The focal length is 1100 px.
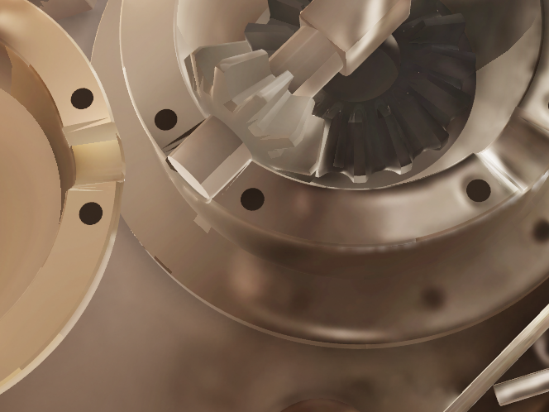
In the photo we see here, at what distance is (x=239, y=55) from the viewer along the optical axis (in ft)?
1.17

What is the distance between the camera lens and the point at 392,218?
362 mm

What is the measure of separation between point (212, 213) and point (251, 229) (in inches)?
0.91

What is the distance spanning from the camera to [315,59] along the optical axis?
37.0cm

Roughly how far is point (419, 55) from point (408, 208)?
7.5 cm

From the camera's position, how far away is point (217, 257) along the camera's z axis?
41.3 cm

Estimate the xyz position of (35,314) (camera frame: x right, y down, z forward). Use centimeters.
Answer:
(-7.7, 3.5, 35.3)

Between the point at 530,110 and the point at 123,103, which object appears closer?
the point at 530,110

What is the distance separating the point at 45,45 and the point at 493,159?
0.523ft

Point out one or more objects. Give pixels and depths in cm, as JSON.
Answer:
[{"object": "bolt", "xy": [538, 380], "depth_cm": 40.3}]

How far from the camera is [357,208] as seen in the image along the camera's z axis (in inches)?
14.31

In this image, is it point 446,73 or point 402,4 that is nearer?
point 402,4

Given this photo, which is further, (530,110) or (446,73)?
(446,73)

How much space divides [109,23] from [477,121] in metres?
0.15

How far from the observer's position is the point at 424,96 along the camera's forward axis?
41.1cm

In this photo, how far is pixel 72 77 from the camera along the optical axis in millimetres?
378

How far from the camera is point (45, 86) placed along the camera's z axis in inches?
14.89

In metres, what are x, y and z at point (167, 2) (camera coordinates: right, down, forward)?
(-0.038, -0.073, 0.391)
